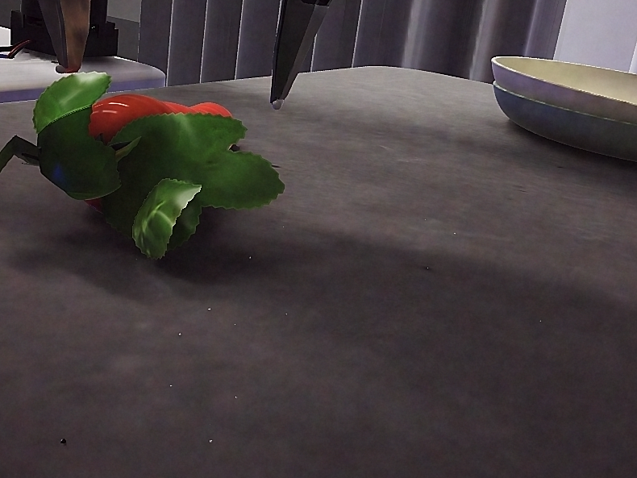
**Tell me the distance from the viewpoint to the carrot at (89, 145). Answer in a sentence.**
The camera sees the carrot at (89, 145) at a depth of 20.8 cm.

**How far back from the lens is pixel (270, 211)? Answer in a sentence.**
The distance from the camera to pixel (270, 211) is 29.1 cm.

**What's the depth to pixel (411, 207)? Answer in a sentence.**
Looking through the camera, pixel (411, 207) is about 32.2 cm away.

